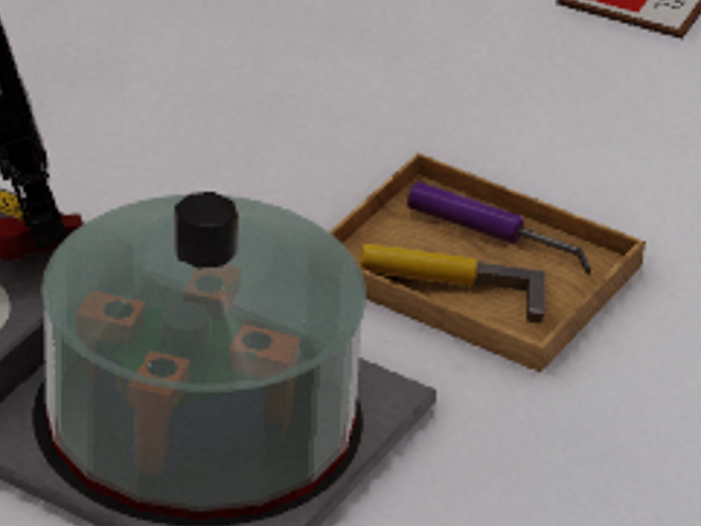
How far back from the lens is pixel (597,236)?
approx. 1.62 m
What's the length of the vector from the transparent dome cover at (205,390) to the pick at (463,213)?
approx. 0.31 m
From this vantage point, how far off is the hex key at (402,260)?
approx. 1.57 m
I want to know how far the pick at (463,213) is from the camera.
approx. 1.62 m
Check whether the distance from the camera to the transparent dome cover at (205,390) is below 3.1 m. (yes/no)
yes
pixel (10,260) further than 1 m from cam
(yes/no)
yes
In terms of depth, which comes first from the camera: pixel (388,440) or pixel (606,10)?
pixel (388,440)
What's the range from the camera to pixel (458,260)?
approx. 1.58 m
